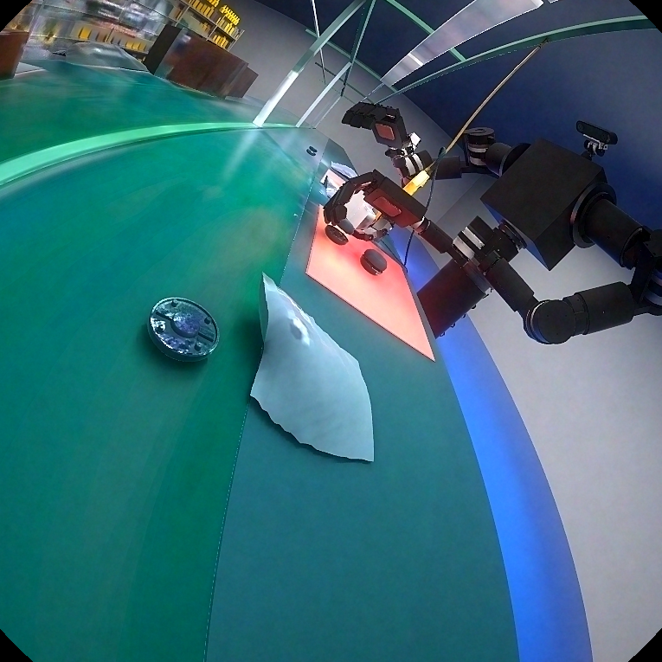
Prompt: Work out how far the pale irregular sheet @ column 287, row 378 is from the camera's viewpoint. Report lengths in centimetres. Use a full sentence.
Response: The distance from the camera to the pale irregular sheet @ column 287, row 378 comes out to 28.6 centimeters.

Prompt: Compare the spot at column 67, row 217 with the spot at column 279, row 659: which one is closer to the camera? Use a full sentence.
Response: Of the spot at column 279, row 659 and the spot at column 67, row 217, the one nearer the lens is the spot at column 279, row 659.

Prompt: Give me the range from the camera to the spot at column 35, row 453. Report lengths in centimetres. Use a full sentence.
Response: The spot at column 35, row 453 lies at roughly 12.0 centimeters from the camera.

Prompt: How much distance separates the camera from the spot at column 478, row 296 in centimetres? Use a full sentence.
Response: The range from the camera to the spot at column 478, row 296 is 90.0 centimeters.

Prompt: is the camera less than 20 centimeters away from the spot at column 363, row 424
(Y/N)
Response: N

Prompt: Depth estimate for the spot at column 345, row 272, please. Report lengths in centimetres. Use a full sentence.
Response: The camera is separated from the spot at column 345, row 272 by 65.3 centimeters.

